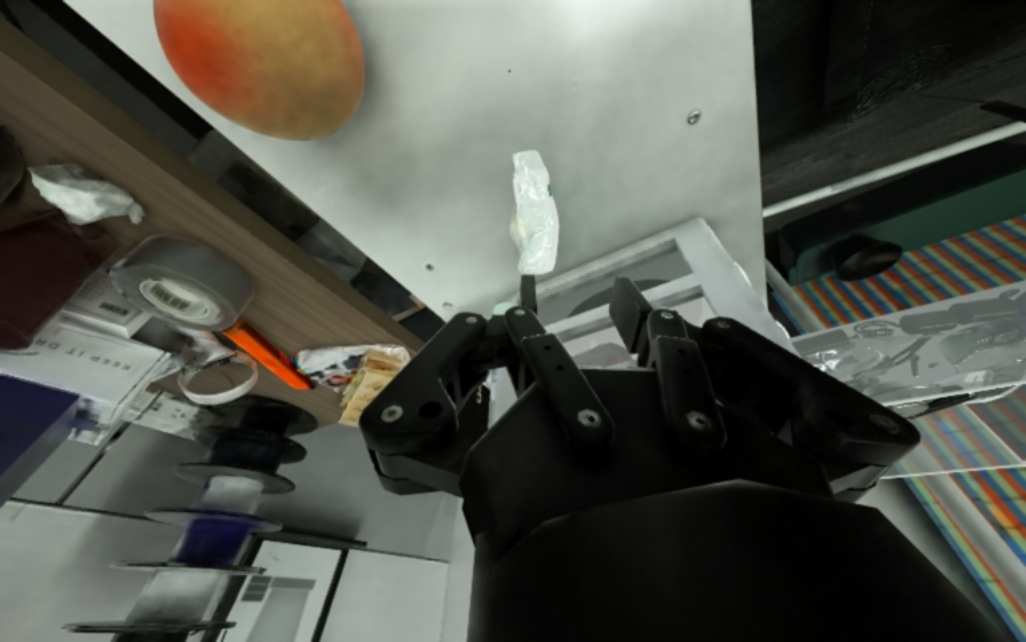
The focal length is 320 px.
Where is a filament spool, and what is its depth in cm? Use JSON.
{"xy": [233, 490], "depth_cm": 58.1}
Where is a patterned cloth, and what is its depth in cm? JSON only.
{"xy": [335, 372], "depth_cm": 56.5}
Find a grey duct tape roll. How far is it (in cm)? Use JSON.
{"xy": [194, 288], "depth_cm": 35.3}
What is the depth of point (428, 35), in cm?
17.0
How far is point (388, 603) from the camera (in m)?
0.997
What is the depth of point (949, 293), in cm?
89.6
